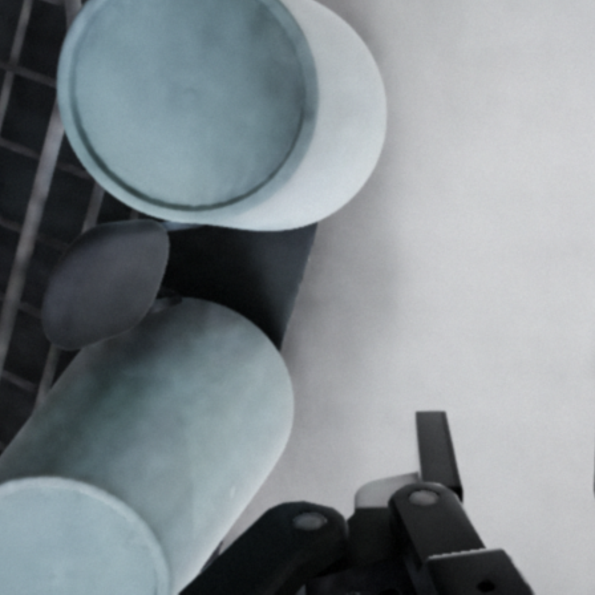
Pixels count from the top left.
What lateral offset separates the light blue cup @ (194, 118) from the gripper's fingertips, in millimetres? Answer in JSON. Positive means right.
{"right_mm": -71}
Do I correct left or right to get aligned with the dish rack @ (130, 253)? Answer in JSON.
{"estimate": "left"}
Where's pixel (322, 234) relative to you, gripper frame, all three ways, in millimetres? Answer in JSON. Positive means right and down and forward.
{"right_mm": -56, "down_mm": -24, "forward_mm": 166}
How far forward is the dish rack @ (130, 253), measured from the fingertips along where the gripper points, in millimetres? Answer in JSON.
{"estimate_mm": 65}
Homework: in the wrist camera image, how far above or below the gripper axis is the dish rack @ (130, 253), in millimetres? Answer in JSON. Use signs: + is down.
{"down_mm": -34}
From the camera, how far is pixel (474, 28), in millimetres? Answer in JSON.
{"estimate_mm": 301}
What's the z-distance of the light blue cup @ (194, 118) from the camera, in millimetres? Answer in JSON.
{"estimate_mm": 161}
